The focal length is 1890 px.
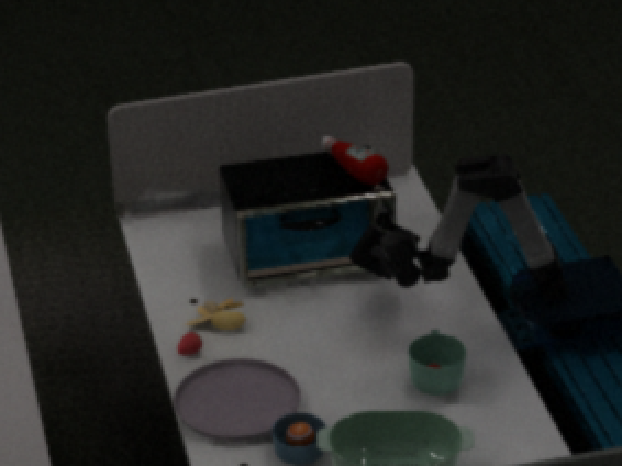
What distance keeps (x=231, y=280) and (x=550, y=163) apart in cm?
182.0

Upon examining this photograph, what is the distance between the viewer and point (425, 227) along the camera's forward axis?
4588 mm

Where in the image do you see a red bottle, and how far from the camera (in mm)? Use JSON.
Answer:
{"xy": [354, 165], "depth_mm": 4331}

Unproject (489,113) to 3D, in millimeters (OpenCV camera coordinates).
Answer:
(583, -392, 6214)

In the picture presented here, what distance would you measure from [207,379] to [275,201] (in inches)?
18.49

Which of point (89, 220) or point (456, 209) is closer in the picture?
point (456, 209)

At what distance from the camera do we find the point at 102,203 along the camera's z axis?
19.014 ft

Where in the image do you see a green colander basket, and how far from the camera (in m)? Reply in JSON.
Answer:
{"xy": [381, 445], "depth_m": 3.867}

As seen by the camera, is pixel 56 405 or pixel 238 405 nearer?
pixel 238 405

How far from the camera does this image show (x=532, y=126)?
6.14 meters

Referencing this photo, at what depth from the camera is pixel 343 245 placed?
4362mm

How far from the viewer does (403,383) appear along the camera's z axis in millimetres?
4074

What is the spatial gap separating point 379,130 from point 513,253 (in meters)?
0.48

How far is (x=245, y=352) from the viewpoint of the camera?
4.18m

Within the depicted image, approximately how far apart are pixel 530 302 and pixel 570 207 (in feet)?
5.28

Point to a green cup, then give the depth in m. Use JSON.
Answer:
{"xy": [442, 354], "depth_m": 4.106}

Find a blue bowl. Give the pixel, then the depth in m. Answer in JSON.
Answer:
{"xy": [308, 456], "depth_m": 3.832}

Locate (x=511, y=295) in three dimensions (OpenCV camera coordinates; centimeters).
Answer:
(44.5, 13.9, 420.9)

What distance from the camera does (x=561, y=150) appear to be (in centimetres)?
600.7

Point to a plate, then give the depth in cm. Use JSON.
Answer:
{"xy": [247, 390], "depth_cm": 405.7}

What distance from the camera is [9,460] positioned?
364.8cm

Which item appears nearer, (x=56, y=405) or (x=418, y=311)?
(x=418, y=311)
